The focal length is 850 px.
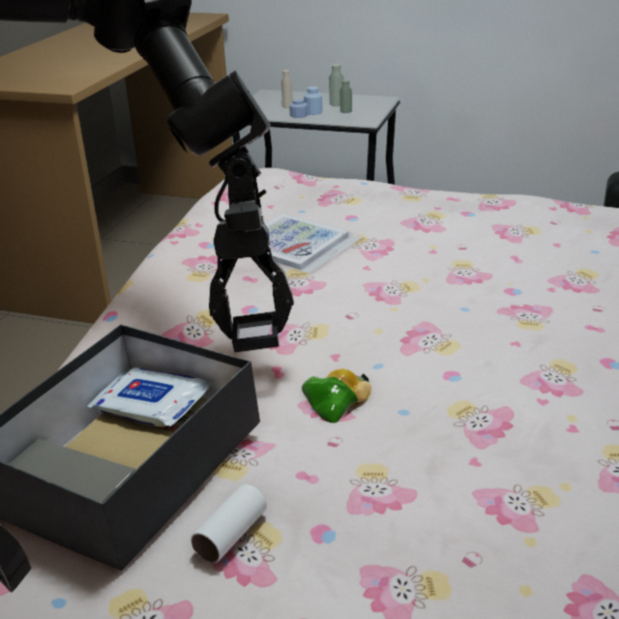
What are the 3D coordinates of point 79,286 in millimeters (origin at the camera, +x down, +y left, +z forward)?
(-71, 718, 2656)

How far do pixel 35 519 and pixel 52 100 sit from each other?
1571mm

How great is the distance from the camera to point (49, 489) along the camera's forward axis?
99.5 centimetres

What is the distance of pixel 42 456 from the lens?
1133mm

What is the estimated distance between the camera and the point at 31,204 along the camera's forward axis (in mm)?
2556

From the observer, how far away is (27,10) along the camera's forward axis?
4.238 ft

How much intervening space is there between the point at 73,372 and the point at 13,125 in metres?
1.469

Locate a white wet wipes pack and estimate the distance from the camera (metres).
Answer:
[176, 393], 1.201 metres

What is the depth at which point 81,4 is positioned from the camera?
132.4 centimetres

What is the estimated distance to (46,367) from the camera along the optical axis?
2509 mm

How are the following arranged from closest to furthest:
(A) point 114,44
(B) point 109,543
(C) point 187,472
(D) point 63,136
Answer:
(B) point 109,543 → (C) point 187,472 → (A) point 114,44 → (D) point 63,136

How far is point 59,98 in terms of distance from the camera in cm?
231.9

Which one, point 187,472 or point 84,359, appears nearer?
point 187,472

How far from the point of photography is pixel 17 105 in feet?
7.867

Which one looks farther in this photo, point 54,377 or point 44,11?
point 44,11

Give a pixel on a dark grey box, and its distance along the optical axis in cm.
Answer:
(98, 526), 97.7 cm

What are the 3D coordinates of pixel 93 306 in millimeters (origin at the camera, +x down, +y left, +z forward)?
(-11, 681, 2678)

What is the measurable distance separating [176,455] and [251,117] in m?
0.510

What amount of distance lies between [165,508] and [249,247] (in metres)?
0.406

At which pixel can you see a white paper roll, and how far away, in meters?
(230, 513), 1.026 meters
